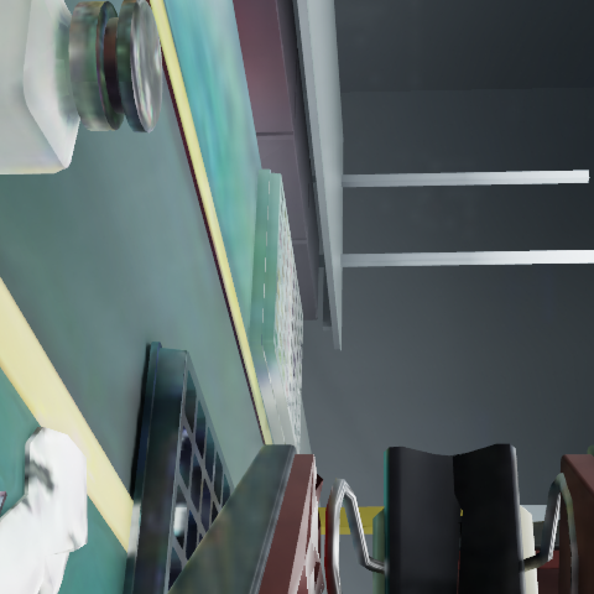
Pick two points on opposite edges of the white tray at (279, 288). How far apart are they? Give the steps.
Physical size ≈ 45.1 cm
Opposite edges: (273, 438), (280, 173)
Apparent size = √((280 − 273)² + (438 − 173)²) = 265 px
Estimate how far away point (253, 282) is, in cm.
163.4
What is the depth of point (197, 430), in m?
1.020
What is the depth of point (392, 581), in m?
0.129
